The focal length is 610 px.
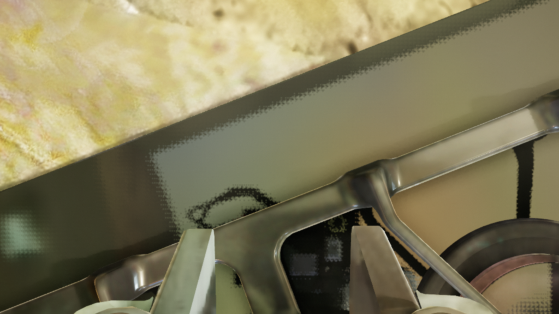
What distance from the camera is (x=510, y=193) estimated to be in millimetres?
317

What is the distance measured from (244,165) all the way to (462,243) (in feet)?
0.391

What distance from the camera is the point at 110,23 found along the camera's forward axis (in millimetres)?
340

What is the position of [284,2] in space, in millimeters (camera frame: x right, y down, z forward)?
(3, -85, 336)

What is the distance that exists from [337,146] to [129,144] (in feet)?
0.366

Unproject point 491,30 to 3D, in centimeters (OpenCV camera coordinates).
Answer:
(11.3, -6.8, 32.7)

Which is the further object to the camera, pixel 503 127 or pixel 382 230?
pixel 503 127

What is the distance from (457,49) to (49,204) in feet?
0.765

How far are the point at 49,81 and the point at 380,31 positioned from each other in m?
0.184

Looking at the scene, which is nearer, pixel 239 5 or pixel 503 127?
pixel 503 127

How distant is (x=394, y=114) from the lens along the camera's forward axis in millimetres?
324

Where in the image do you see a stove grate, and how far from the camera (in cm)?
(263, 236), 29.2 cm

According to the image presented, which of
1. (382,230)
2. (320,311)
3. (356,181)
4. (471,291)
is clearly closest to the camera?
(382,230)

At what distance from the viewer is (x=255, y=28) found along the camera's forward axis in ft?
1.101

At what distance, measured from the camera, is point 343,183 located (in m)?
0.292

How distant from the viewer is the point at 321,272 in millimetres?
317

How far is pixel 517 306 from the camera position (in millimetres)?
285

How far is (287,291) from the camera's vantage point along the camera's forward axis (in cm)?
28.9
